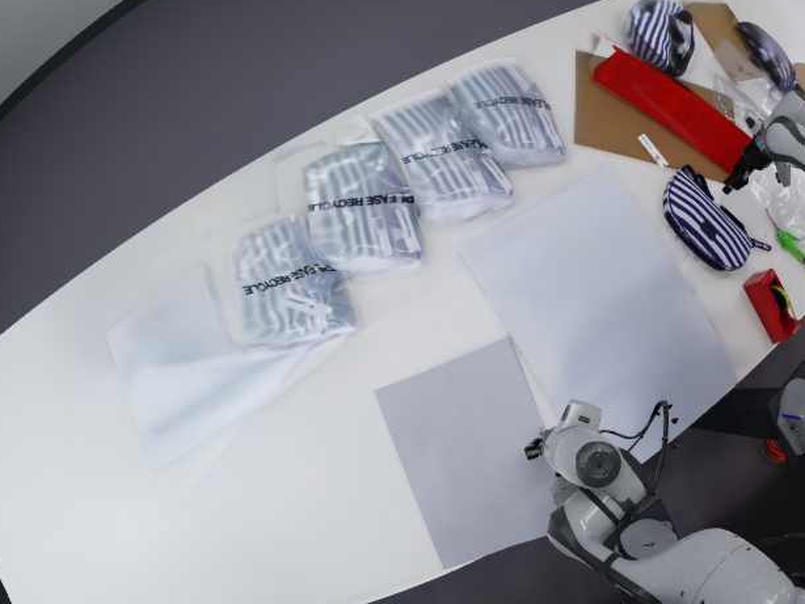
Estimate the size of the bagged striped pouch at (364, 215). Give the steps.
Actual size ≈ 32.8 cm
Edge pixels: (355, 148), (373, 278)
Size in pixels = √((373 − 355)² + (278 − 148)²) = 131 px
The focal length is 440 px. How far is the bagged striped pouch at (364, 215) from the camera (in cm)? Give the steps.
Depth = focal length × actual size ÷ size in pixels = 440 × 32.8 ÷ 131 = 110.2 cm
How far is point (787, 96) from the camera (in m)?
0.62
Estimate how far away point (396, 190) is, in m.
1.05
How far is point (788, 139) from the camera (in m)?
0.58
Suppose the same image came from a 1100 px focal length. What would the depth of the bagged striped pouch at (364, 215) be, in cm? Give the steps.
Depth = focal length × actual size ÷ size in pixels = 1100 × 32.8 ÷ 131 = 275.4 cm
